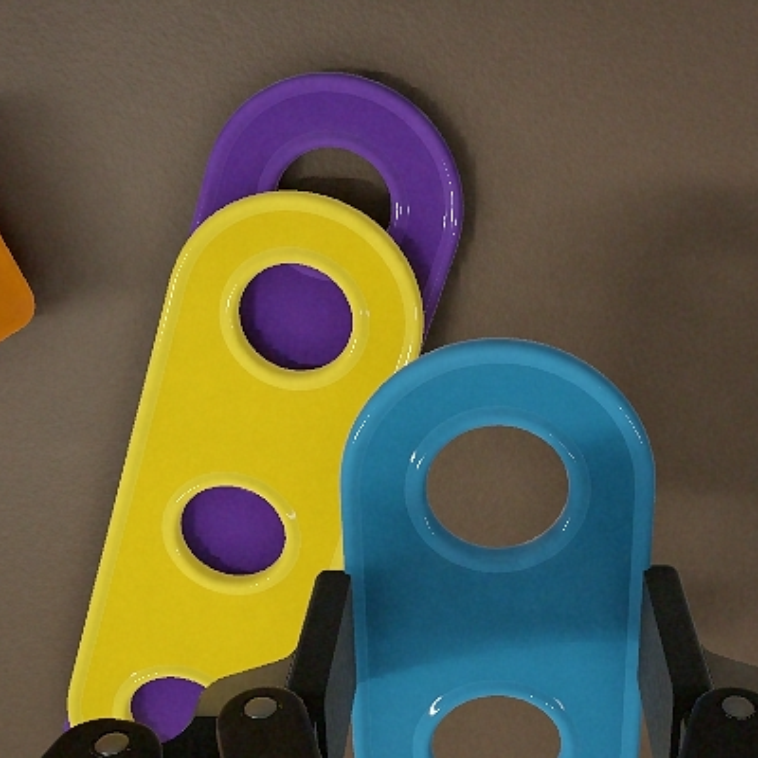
Distance, please: fingertips to the long purple plate near x=431, y=165. Report lengths in metres. Number only.
0.085

